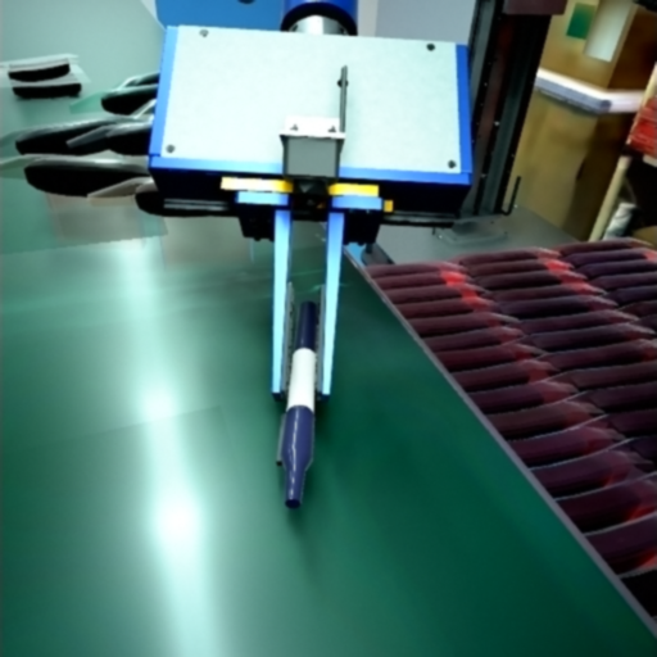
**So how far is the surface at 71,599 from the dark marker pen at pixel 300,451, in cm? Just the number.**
9.9

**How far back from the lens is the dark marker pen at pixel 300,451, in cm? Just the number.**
21.2

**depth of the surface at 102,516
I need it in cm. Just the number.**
22.0

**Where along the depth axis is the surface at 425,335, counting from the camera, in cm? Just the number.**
41.7

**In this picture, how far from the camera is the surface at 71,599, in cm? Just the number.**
19.3

